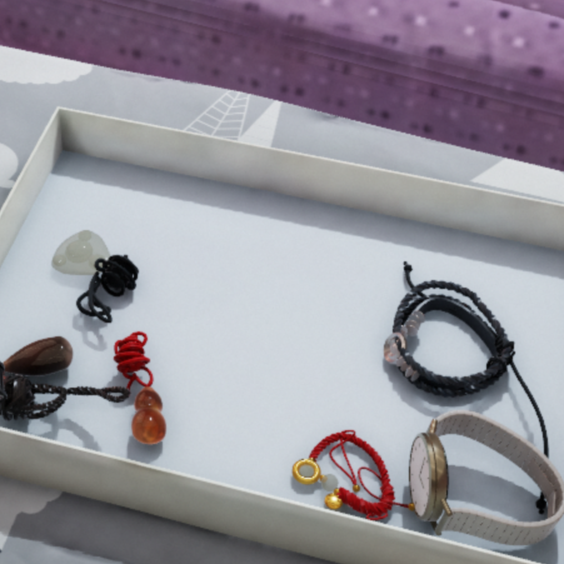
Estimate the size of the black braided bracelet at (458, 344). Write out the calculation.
Real size ≈ 6.3 cm
Endpoints: (395, 317), (507, 366)
Size in pixels = sqrt((507 - 395)^2 + (366 - 317)^2) = 122 px
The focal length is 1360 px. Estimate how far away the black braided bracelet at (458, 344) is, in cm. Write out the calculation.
Distance from the camera = focal length * real size / size in pixels = 1360 * 6.3 / 122 = 70.2 cm
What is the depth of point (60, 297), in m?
0.760
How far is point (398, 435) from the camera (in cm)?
69.0
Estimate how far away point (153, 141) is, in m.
0.827
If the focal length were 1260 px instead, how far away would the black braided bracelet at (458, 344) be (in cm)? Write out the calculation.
Distance from the camera = focal length * real size / size in pixels = 1260 * 6.3 / 122 = 65.1 cm
